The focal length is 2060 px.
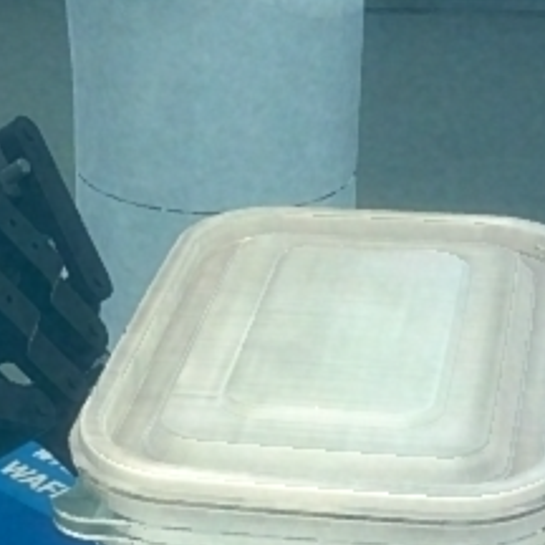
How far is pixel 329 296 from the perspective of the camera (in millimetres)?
571

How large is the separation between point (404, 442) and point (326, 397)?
27 mm

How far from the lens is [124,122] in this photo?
2.482ft

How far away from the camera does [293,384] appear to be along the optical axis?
1.709ft

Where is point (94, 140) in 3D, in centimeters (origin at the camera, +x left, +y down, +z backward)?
(6.7, -5.0, -77.3)

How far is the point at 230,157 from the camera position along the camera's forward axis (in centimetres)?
75.1

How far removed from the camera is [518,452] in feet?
1.658

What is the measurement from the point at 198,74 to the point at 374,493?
29.5 centimetres

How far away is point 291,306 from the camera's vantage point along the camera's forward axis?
1.854ft

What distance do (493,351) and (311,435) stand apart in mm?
66

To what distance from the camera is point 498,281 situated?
1.918 ft

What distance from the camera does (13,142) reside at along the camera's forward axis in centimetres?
59.0

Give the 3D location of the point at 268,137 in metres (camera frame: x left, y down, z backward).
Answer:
(0.001, -0.049, -0.752)

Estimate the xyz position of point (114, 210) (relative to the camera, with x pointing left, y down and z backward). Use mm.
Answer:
(59, -23, -774)

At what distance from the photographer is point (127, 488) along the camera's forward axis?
0.485 meters
